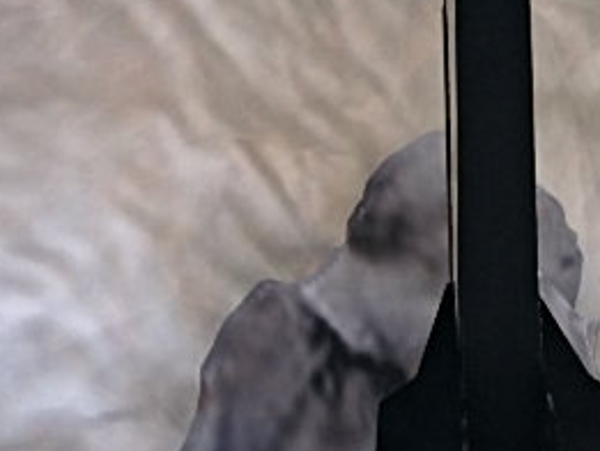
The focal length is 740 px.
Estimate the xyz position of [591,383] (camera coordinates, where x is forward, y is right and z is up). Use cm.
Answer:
(10.7, 4.5, -2.4)

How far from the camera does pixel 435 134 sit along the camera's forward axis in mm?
664

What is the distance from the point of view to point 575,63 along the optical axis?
0.872 metres

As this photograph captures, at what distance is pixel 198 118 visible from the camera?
72.3 cm

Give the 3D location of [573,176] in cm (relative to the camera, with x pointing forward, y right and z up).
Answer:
(74.4, 28.8, 5.2)

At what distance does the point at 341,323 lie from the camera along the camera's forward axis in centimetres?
54.8

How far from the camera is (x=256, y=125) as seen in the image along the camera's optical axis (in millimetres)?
729

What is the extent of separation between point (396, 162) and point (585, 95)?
1.041ft

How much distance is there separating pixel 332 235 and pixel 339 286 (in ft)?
0.420

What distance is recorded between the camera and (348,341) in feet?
1.788

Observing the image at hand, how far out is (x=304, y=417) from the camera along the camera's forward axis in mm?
513

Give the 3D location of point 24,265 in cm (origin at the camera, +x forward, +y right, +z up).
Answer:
(62.1, -20.9, -3.1)

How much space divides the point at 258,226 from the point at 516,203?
562 millimetres

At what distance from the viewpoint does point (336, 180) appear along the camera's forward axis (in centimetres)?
71.1

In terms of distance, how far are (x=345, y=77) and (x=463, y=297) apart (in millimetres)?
700

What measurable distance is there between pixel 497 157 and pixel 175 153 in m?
0.596

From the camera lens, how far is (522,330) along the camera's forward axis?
0.116m
